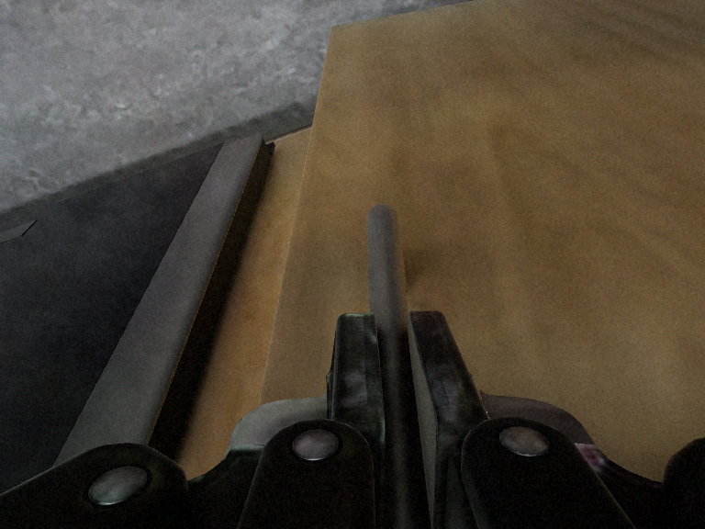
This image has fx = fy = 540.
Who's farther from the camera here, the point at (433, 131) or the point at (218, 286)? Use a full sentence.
Between the point at (433, 131) and the point at (218, 286), the more distant from the lens is the point at (218, 286).

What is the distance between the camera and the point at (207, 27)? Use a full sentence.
Seen from the camera, the point at (207, 27) lies at a depth of 61.8cm.

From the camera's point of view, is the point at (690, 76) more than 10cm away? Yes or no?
Yes

